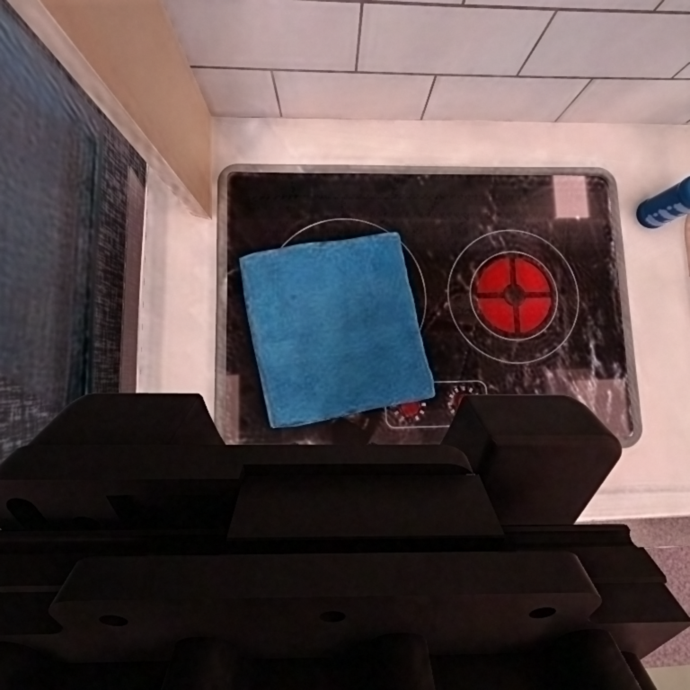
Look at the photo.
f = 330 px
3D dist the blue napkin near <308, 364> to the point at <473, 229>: 5.7 in
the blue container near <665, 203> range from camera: 8.4 in
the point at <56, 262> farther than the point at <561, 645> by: 8.2 in
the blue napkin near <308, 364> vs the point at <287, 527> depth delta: 6.5 in
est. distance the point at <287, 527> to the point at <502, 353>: 8.4 in
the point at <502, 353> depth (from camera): 8.5 in
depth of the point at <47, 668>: 1.3 in
